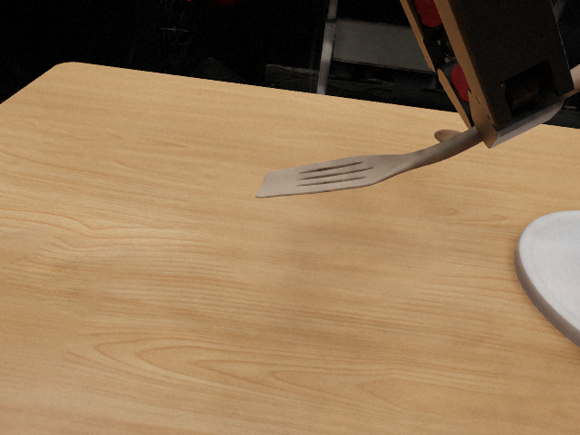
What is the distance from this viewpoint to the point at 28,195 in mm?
453

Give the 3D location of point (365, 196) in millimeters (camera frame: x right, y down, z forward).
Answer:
(77, -22, 506)

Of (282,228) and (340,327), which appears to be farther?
(282,228)

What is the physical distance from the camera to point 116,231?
0.424 metres

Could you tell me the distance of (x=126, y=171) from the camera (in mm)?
499

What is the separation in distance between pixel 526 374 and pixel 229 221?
264 mm

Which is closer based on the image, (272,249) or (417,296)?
(417,296)

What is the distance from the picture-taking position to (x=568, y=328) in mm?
373

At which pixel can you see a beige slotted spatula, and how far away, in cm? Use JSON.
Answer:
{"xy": [288, 182], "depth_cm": 35.2}

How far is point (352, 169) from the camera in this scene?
1.164 feet

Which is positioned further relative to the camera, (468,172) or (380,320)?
(468,172)

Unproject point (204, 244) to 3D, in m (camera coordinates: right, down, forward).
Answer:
(-0.072, 0.023, 0.422)

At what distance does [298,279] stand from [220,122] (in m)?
0.279

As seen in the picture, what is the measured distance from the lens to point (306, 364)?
0.334 metres

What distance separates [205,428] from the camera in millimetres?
291

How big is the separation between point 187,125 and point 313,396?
380 mm

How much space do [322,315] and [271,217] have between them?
12.5 centimetres

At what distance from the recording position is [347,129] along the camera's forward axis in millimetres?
624
